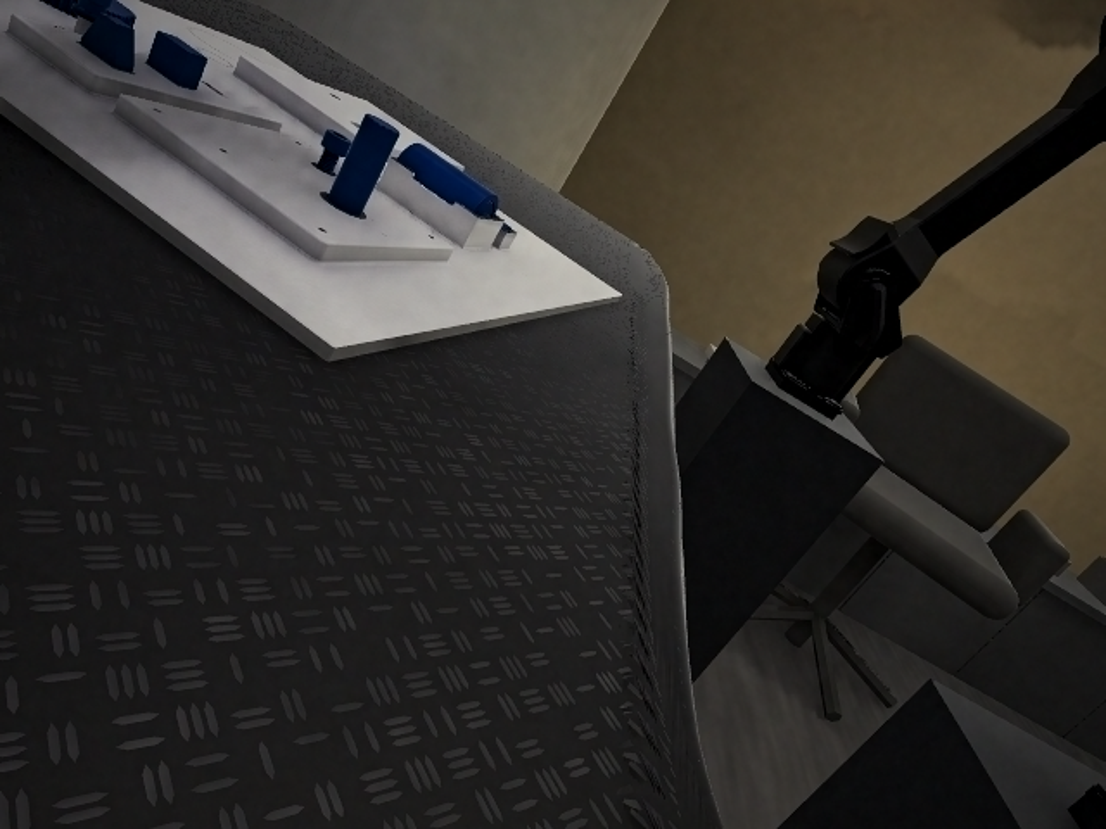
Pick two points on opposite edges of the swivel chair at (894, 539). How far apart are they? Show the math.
Real size ≈ 88.5 cm
Endpoints: (791, 643), (1029, 405)
Size in pixels = sqrt((1029 - 791)^2 + (643 - 405)^2) = 337 px
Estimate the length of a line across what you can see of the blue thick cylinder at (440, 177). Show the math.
Real size ≈ 6.3 cm
Endpoints: (402, 151), (494, 213)
Size in pixels = sqrt((494 - 402)^2 + (213 - 151)^2) = 111 px
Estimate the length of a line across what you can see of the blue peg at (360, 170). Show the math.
Real size ≈ 4.2 cm
Endpoints: (342, 209), (384, 121)
Size in pixels = sqrt((384 - 342)^2 + (209 - 121)^2) = 98 px
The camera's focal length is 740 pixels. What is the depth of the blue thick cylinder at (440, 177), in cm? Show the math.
Depth = focal length * real size / size in pixels = 740 * 6.3 / 111 = 42.0 cm
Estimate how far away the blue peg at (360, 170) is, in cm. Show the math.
Depth = focal length * real size / size in pixels = 740 * 4.2 / 98 = 31.7 cm
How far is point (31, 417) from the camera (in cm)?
14.6
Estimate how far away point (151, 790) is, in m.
0.100
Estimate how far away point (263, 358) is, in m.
0.213
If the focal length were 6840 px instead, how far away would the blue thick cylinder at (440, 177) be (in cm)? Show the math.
Depth = focal length * real size / size in pixels = 6840 * 6.3 / 111 = 388.2 cm
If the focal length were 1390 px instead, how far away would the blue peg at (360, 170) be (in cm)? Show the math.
Depth = focal length * real size / size in pixels = 1390 * 4.2 / 98 = 59.6 cm
